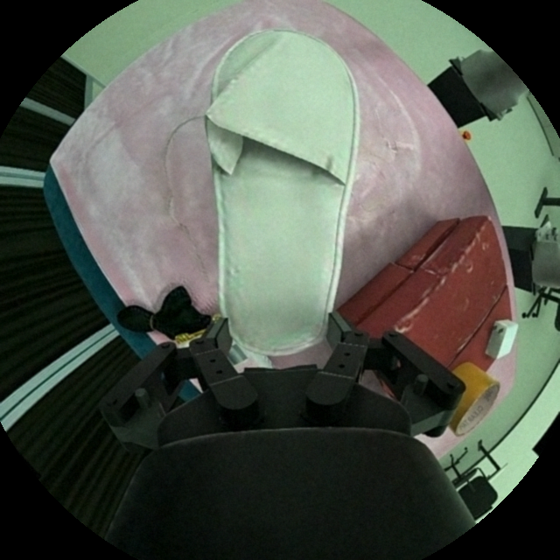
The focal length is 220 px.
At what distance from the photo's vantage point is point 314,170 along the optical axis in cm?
12.7

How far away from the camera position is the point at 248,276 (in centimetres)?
14.0

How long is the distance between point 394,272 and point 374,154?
167 millimetres

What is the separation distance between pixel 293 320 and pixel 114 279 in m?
0.301

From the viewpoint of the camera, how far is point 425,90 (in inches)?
8.50

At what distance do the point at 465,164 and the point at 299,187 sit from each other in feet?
1.219

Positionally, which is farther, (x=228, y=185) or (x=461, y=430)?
(x=461, y=430)

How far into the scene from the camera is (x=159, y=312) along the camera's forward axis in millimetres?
272

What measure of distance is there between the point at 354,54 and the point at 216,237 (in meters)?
0.389

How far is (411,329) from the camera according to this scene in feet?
0.595

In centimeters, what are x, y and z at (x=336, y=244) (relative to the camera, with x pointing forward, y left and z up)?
(13.7, -3.7, 2.3)

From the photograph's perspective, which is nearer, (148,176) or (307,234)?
(307,234)

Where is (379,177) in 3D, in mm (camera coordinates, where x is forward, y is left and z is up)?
(255, -138, 143)

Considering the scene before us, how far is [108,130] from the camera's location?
218 millimetres

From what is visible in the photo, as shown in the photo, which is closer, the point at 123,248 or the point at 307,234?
the point at 307,234

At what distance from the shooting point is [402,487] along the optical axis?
1.5 cm

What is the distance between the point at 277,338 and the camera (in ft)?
0.492
